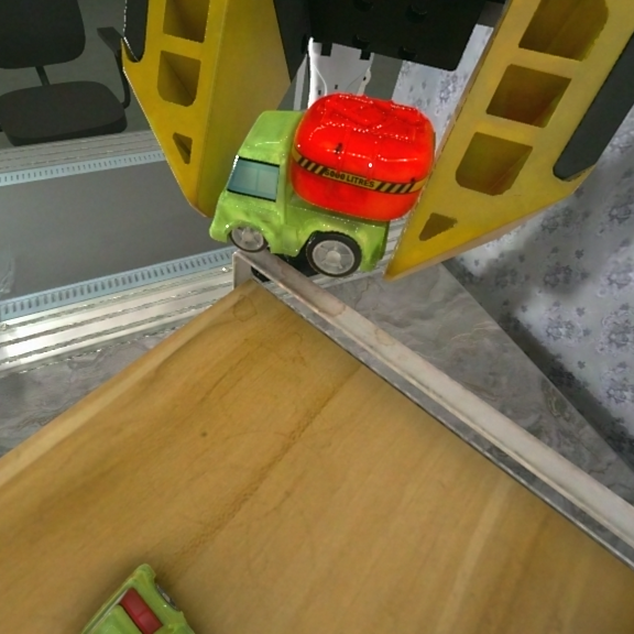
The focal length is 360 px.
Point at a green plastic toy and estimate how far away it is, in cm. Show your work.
Location: (280, 195)
Opposite edges: (238, 150), (413, 206)
Apparent size = √((413 - 238)² + (206 - 150)²) = 184 px
Actual size ≈ 4.0 cm
Depth = focal length × actual size / apparent size = 360 × 4.0 / 184 = 7.8 cm
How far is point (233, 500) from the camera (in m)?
0.129
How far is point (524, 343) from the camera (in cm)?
64.5
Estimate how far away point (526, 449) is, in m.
0.122
